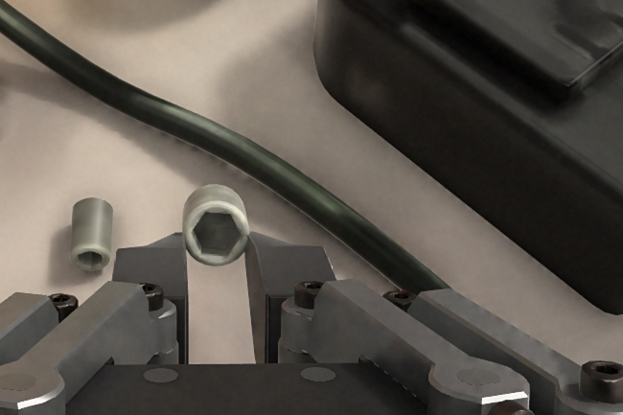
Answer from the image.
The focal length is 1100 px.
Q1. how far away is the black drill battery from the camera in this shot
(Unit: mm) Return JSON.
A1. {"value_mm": 237}

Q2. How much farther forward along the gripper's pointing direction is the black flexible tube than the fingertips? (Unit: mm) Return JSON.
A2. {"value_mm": 47}

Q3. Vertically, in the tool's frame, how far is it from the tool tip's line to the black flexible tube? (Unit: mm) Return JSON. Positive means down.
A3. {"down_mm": -22}

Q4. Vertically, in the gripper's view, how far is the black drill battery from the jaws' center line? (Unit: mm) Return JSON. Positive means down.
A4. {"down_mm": -33}

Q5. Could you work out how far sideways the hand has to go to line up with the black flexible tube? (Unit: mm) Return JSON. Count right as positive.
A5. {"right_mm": -18}

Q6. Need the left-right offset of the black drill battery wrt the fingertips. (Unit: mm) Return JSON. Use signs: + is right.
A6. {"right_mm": 80}

